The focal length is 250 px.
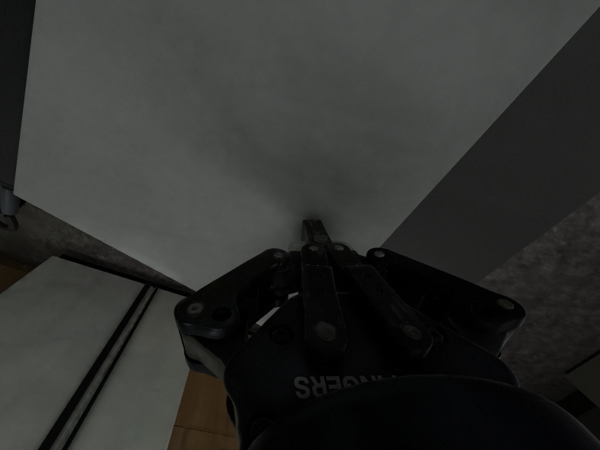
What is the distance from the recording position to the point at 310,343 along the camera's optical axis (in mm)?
70

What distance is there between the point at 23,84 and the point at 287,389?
220 millimetres

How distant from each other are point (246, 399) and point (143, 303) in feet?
4.87

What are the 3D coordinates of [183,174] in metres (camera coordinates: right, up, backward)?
(-0.078, 0.032, -0.160)

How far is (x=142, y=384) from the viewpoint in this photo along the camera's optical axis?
0.91 metres

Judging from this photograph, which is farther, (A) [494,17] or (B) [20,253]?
(B) [20,253]

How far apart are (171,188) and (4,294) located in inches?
56.06

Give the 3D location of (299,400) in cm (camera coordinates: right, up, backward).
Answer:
(-0.1, -4.4, -6.0)

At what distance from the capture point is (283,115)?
0.493 ft

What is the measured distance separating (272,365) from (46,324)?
1.39 metres

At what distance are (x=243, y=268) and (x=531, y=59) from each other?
0.565 feet

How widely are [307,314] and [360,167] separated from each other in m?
0.11

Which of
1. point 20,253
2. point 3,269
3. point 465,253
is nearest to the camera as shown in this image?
point 465,253

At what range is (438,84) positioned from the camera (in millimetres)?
148

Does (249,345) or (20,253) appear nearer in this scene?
(249,345)

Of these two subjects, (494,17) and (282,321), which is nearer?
(282,321)

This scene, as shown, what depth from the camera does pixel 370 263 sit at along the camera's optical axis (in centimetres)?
12.5

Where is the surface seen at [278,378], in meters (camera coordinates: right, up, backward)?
(-0.007, -0.042, -0.065)

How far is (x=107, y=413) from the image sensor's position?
0.77 meters

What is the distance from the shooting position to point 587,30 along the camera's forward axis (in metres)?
0.31

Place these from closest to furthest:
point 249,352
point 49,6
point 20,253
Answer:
point 249,352 → point 49,6 → point 20,253

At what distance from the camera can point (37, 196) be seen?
0.16 metres

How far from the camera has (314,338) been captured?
71 mm
